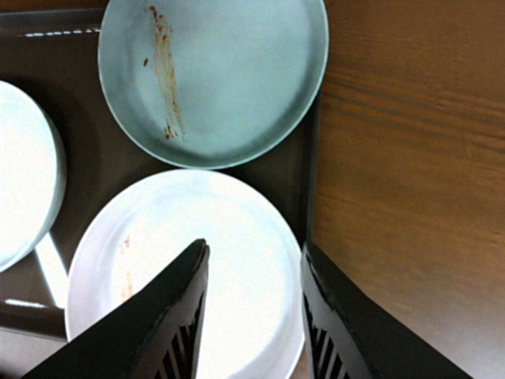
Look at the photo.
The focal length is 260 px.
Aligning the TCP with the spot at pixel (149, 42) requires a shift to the left.
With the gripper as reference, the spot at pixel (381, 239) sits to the right.
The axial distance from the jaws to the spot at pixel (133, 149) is 5.9 inches.
